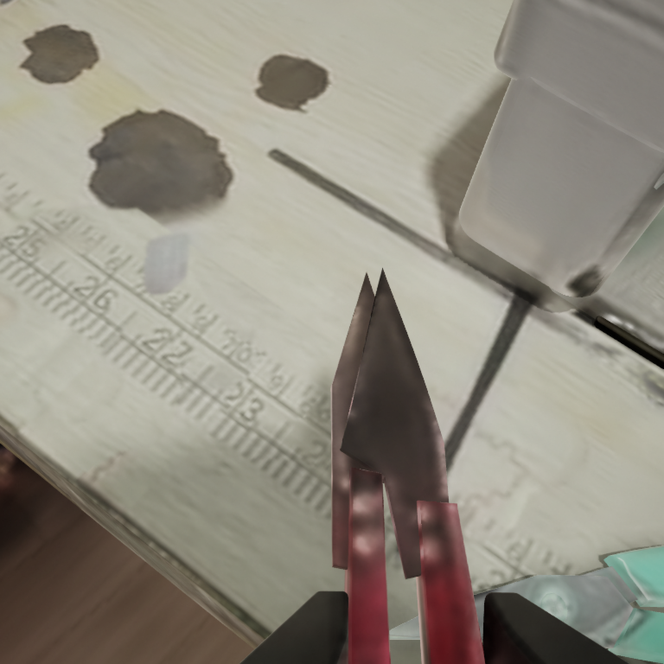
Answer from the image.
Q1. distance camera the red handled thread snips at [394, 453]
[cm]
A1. The red handled thread snips at [394, 453] is at a depth of 11.4 centimetres.

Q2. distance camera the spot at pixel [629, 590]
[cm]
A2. The spot at pixel [629, 590] is at a depth of 17.9 centimetres.

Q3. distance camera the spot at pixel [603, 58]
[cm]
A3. The spot at pixel [603, 58] is at a depth of 15.2 centimetres.

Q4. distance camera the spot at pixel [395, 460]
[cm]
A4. The spot at pixel [395, 460] is at a depth of 11.4 centimetres.

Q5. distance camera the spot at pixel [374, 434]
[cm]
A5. The spot at pixel [374, 434] is at a depth of 11.5 centimetres.

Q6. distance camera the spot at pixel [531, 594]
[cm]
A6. The spot at pixel [531, 594] is at a depth of 17.5 centimetres.

